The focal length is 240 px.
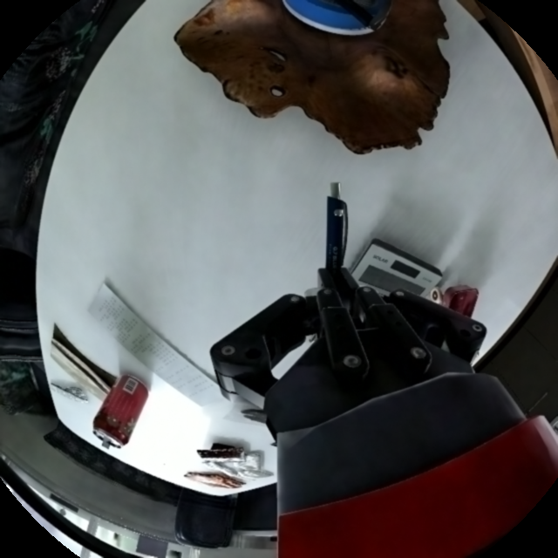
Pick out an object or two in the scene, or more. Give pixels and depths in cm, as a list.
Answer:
- red soda can (109, 418): 24.0 cm
- small transparent wrapper (67, 389): 37.0 cm
- long white receipt (184, 382): 32.5 cm
- dark blue pen (333, 220): 14.4 cm
- black white small package (231, 452): 40.4 cm

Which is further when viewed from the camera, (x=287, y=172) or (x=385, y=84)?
(x=287, y=172)

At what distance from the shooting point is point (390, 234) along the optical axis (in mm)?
228

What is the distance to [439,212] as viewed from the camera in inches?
8.45

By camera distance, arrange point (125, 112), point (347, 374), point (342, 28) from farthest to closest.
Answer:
point (125, 112) → point (342, 28) → point (347, 374)

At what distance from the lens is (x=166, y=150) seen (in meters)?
0.190

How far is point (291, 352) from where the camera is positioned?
0.296 metres

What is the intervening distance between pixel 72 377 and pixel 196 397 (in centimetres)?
33.6

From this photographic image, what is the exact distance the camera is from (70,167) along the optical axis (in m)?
0.185

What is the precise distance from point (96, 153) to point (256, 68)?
199mm

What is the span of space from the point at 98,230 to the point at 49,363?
0.439 metres

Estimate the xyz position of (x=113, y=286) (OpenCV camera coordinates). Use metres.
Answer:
(-0.215, 0.010, 0.255)

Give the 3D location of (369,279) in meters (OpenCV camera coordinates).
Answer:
(0.092, 0.000, 0.229)

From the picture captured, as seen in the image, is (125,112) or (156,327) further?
(156,327)

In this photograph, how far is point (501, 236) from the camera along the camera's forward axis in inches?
8.74

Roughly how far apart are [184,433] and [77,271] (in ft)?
1.299

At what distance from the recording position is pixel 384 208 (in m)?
0.216

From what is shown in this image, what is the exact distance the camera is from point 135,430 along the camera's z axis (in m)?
0.433
